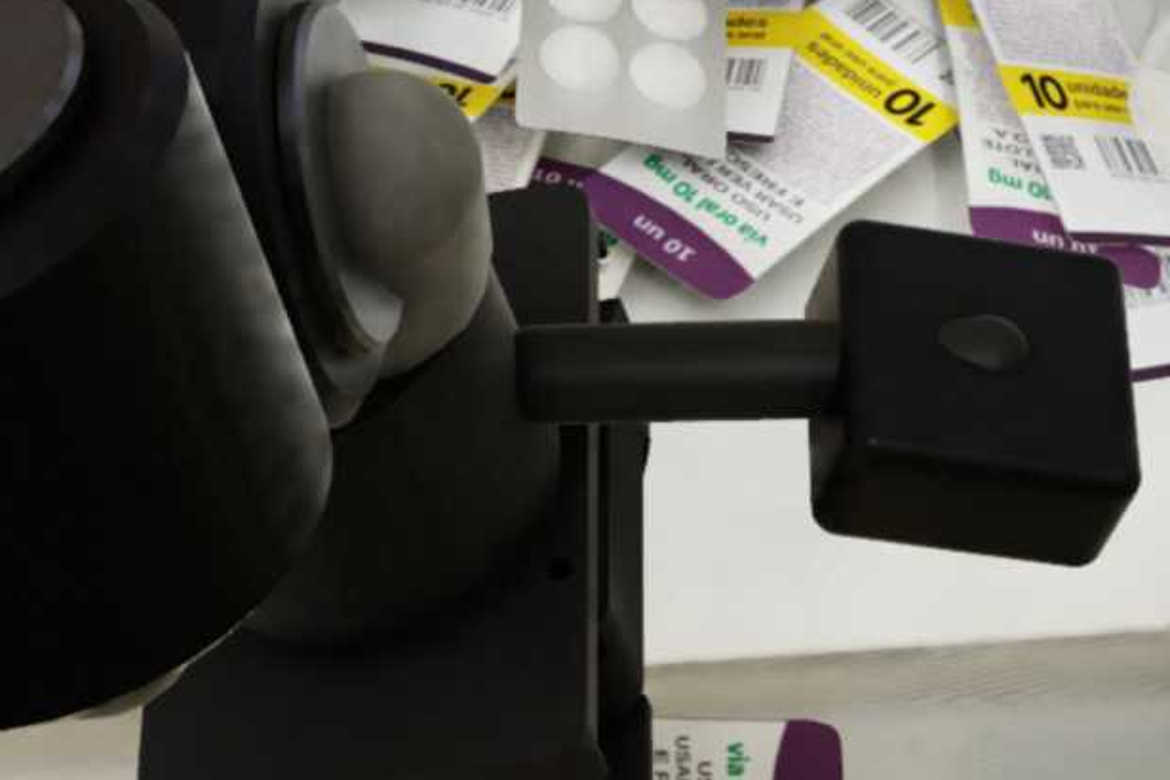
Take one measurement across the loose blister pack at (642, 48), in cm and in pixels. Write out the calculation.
Physical size ~ 4.2 cm
Edges: (519, 48), (726, 48)
Size in pixels = 726 - 519 = 207 px
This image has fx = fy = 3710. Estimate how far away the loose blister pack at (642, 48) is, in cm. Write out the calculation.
Depth = focal length * physical size / size in pixels = 3710 * 4.2 / 207 = 75.3 cm
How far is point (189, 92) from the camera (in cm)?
36.5
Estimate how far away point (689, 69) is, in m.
0.707
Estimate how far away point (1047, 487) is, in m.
0.500
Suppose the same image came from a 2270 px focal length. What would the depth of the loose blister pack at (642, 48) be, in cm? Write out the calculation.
Depth = focal length * physical size / size in pixels = 2270 * 4.2 / 207 = 46.1 cm
